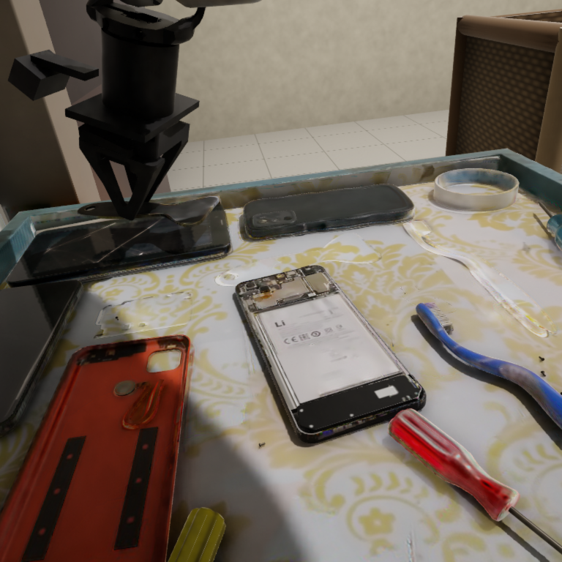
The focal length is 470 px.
distance camera the red screwdriver at (x=432, y=452)
Report lengths in meters. Number only.
0.215

From the spot at (x=362, y=197), how far is the blue toothbrush at (x=490, y=364), in meters? Number only.
0.264

Guess how far the blue toothbrush at (x=490, y=364) is from the lens. Report lengths in meters. Number only.
0.264

Okay, the dark grey phone case at (x=364, y=211) versus the spot at (x=182, y=175): which one's closer to the camera?
dark grey phone case at (x=364, y=211)

